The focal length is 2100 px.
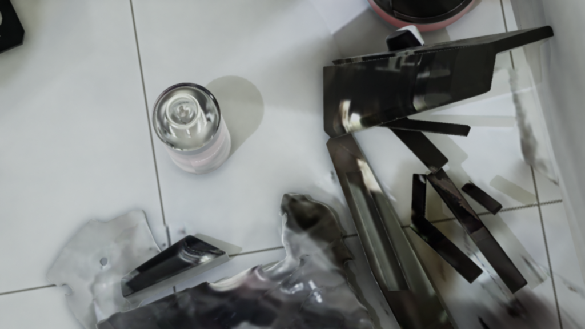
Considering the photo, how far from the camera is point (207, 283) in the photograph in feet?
7.334

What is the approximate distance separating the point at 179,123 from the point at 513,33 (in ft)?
1.181

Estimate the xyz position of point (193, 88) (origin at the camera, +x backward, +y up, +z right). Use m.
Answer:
(-2.181, 0.078, -0.102)

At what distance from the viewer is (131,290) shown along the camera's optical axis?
2232 mm

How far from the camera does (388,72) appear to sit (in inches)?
86.61

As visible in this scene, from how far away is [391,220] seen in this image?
2.297 meters

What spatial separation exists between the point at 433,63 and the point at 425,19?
188mm

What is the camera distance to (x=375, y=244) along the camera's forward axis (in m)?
2.300

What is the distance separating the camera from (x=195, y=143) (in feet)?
7.140

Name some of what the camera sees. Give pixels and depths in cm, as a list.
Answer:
- cylindrical can (192, 148): 217.8 cm

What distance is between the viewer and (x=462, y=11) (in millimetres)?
2311

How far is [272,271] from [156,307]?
13.1 cm

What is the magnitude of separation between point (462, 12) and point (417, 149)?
17.7 centimetres

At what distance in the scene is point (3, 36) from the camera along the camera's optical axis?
2366mm

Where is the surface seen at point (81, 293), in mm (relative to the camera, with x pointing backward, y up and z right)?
(-2305, -141, -231)
